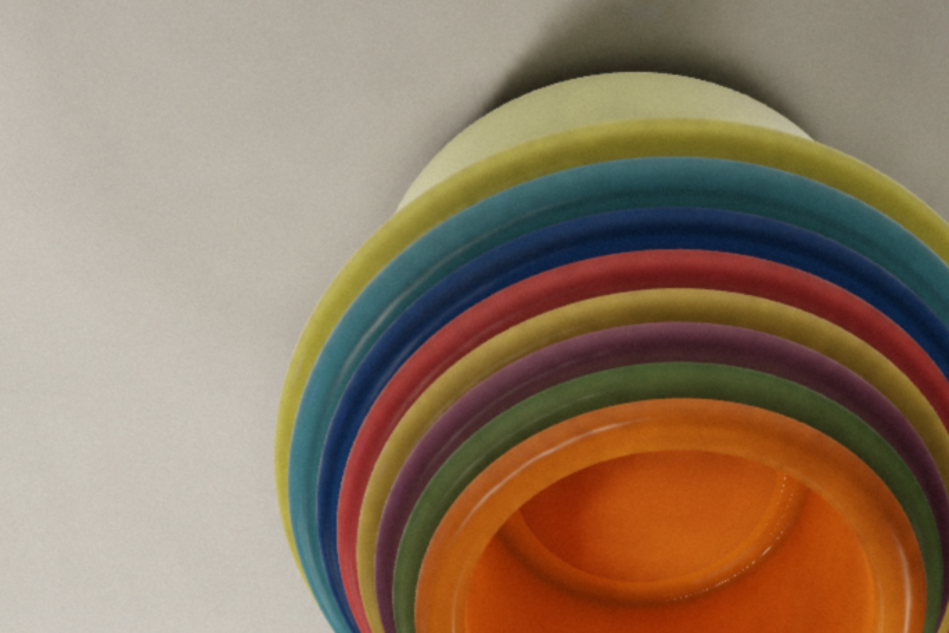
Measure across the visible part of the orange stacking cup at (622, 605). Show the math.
True span ≈ 5.0 cm
Edges: (414, 605), (926, 605)
Span in the image = 926 − 414 = 512 px
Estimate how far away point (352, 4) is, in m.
0.21
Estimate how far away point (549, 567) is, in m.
0.20
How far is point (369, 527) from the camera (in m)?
0.18
